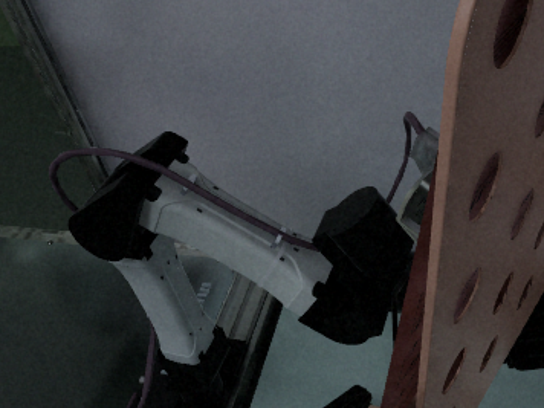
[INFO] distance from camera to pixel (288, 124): 85 cm
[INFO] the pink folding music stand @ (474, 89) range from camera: 11 cm
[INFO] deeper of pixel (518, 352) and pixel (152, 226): pixel (152, 226)
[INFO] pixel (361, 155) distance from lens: 84 cm
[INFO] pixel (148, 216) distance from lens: 52 cm
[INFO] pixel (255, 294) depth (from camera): 97 cm
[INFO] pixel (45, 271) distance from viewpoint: 110 cm
